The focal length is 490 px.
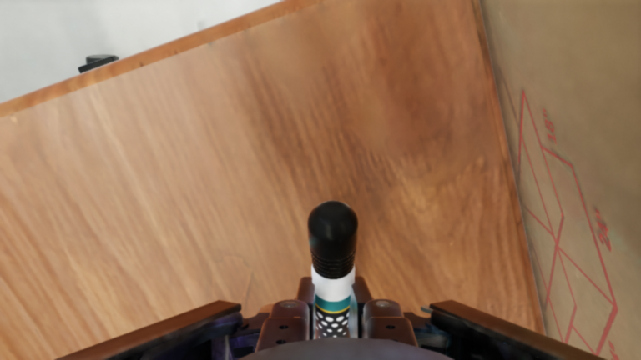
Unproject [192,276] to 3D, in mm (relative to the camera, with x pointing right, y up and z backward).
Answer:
(-66, -49, -250)

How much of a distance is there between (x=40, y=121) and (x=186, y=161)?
0.214 feet

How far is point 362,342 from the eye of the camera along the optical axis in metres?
0.066

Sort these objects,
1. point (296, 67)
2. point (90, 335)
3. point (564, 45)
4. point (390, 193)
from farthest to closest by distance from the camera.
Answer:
1. point (90, 335)
2. point (390, 193)
3. point (296, 67)
4. point (564, 45)

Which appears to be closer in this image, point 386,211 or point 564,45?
point 564,45

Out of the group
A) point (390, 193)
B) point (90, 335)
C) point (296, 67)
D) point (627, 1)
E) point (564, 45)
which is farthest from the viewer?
point (90, 335)

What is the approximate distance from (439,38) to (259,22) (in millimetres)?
77

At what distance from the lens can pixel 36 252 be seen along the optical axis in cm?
24.1

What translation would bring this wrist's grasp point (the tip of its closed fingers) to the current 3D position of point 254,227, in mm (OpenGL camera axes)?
(-37, 27, -42)

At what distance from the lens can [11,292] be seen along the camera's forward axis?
0.249 metres

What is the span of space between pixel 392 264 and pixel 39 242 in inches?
6.93

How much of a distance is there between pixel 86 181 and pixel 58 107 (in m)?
0.036

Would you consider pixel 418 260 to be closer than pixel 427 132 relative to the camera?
No

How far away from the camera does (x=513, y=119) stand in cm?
22.6

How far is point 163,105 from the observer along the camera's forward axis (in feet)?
0.709

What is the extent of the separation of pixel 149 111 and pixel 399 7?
0.117 metres

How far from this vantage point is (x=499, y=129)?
0.227 meters

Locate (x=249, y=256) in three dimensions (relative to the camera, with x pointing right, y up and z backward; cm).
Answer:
(-3.6, -3.9, -24.7)

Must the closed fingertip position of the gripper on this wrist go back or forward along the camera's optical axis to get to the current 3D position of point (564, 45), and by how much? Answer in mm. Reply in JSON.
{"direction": "back", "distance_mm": 44}

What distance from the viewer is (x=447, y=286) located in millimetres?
259

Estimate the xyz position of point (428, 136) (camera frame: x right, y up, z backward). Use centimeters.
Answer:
(5.0, 2.0, -22.7)

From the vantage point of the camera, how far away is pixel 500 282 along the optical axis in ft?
0.851

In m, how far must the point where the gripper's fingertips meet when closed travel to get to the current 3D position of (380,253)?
0.058

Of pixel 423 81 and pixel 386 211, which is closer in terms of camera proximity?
pixel 423 81

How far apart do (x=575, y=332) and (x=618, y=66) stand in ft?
0.525

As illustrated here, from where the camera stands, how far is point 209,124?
0.723ft

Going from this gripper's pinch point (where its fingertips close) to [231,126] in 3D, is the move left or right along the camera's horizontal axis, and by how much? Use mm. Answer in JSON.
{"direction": "left", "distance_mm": 45}
